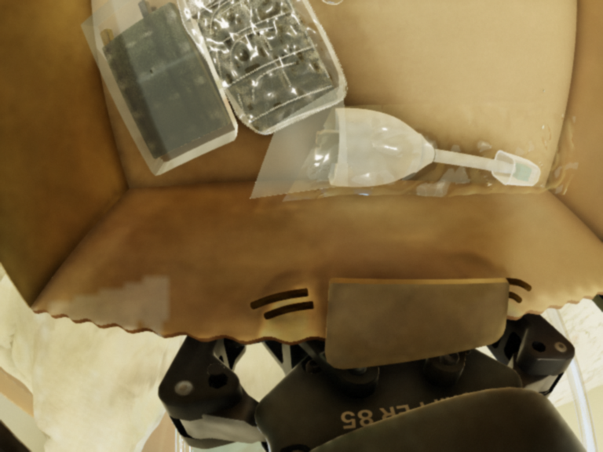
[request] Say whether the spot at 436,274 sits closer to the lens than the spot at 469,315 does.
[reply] No.
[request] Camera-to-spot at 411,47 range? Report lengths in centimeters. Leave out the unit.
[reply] 10.8
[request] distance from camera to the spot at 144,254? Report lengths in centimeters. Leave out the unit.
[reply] 10.3
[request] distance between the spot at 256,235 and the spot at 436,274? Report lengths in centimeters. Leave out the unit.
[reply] 6.9
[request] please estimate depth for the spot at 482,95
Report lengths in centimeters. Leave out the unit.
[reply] 11.7
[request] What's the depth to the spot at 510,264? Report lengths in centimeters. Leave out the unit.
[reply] 9.4
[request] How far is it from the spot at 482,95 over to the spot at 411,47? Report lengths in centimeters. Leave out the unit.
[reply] 4.6
